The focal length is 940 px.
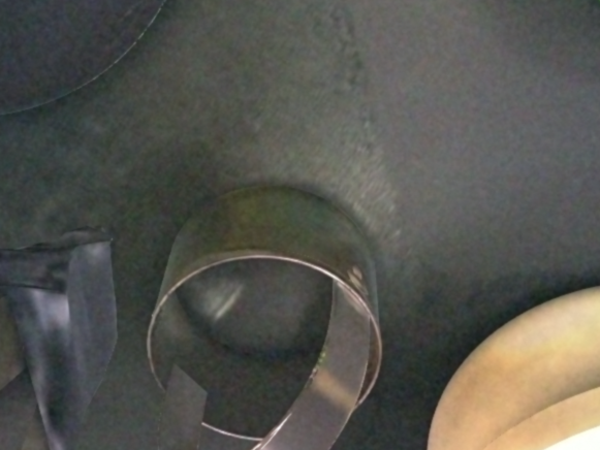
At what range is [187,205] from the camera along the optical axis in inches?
9.10

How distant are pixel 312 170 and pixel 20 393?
0.14 metres

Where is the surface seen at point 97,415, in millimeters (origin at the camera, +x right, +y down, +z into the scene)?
(-57, 54, 267)

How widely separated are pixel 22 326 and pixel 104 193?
0.14m

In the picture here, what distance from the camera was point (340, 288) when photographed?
20.1cm

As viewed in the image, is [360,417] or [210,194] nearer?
[210,194]

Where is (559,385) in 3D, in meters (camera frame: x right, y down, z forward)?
(0.057, 0.036, 0.206)

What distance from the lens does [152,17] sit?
0.20 metres

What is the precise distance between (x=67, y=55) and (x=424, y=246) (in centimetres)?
9.7

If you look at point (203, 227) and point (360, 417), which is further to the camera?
point (360, 417)

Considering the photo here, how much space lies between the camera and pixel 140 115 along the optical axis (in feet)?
0.72

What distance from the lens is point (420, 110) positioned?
0.710 feet

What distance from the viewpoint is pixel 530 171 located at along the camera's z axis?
0.22 metres

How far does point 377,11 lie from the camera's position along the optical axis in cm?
20.5

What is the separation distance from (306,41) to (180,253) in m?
0.06

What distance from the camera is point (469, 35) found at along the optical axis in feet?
0.68

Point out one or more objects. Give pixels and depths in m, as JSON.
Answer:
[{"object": "biscuit cutter", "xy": [319, 380], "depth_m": 0.180}]

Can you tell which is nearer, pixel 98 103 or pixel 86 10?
pixel 86 10
